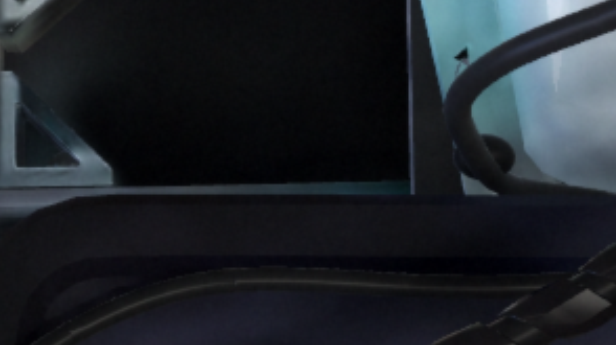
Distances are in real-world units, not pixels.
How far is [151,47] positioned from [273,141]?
5.3 cm

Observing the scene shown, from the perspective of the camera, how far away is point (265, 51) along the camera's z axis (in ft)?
2.115

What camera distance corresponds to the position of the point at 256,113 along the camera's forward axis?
0.641 metres

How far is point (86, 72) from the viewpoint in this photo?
2.110 feet

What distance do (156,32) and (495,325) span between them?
0.291m

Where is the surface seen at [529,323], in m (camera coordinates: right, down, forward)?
(0.044, 0.030, 0.377)

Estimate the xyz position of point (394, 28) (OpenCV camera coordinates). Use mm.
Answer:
(30, -50, 646)

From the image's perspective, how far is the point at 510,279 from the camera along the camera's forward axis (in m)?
0.424

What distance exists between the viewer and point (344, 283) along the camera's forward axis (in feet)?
1.384

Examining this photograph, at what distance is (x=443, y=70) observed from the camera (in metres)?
0.588

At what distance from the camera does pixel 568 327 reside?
37.6cm

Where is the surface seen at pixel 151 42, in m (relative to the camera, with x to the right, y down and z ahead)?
(-0.054, -0.045, 0.645)

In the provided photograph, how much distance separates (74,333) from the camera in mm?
416

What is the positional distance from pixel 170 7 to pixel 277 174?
7.0 cm

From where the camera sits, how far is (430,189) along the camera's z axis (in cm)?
58.5

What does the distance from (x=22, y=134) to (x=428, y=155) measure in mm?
140

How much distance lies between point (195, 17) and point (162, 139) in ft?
0.145
